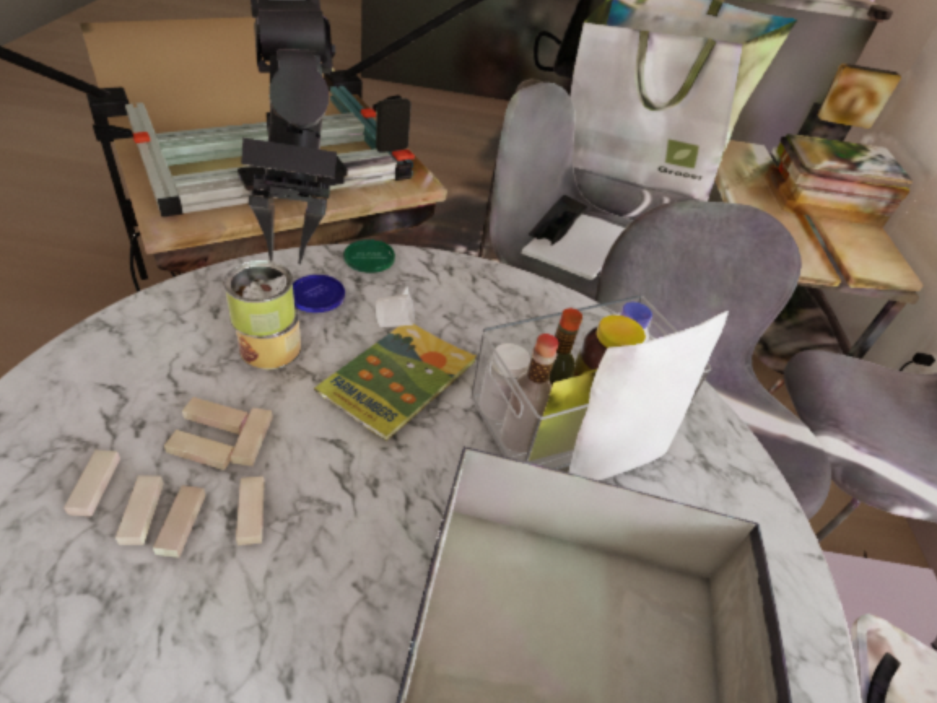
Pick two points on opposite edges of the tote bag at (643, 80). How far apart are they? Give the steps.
Real span ≈ 49.8 cm
Opposite edges: (575, 63), (743, 106)
Span in the image = √((743 - 575)² + (106 - 63)²) = 173 px
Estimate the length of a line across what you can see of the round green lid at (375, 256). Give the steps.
Real span ≈ 8.7 cm
Opposite edges: (343, 256), (395, 256)
Span in the image = 395 - 343 = 52 px
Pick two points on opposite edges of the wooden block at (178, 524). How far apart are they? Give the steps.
Real span ≈ 7.8 cm
Opposite edges: (164, 556), (196, 486)
Span in the image = √((196 - 164)² + (556 - 486)²) = 77 px
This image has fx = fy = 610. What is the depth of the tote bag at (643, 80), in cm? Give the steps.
Distance from the camera = focal length · real span / span in the image = 610 · 49.8 / 173 = 175.6 cm
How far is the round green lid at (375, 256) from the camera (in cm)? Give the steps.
Distance from the camera = focal length · real span / span in the image = 610 · 8.7 / 52 = 102.1 cm
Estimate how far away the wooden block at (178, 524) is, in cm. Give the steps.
Distance from the camera = focal length · real span / span in the image = 610 · 7.8 / 77 = 61.8 cm
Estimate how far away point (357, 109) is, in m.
1.48
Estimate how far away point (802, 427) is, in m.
1.24
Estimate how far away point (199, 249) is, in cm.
112.7
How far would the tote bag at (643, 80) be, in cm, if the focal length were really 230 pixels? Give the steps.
Distance from the camera = focal length · real span / span in the image = 230 · 49.8 / 173 = 66.2 cm
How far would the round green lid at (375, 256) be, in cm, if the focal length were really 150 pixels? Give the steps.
Distance from the camera = focal length · real span / span in the image = 150 · 8.7 / 52 = 25.1 cm
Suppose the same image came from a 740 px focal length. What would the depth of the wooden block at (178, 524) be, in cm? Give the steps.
Distance from the camera = focal length · real span / span in the image = 740 · 7.8 / 77 = 75.0 cm
